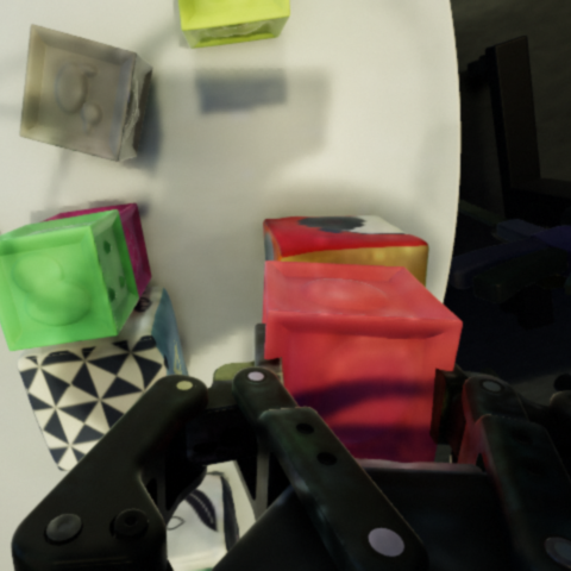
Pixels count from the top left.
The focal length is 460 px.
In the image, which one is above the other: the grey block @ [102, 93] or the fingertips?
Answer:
the grey block @ [102, 93]
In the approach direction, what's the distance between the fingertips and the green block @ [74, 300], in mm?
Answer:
~45 mm
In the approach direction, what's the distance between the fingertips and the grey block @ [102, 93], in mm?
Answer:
~100 mm
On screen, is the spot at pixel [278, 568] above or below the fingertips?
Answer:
below
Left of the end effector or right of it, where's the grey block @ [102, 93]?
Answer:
left
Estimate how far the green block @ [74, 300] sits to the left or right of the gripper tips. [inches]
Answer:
4.4 in left
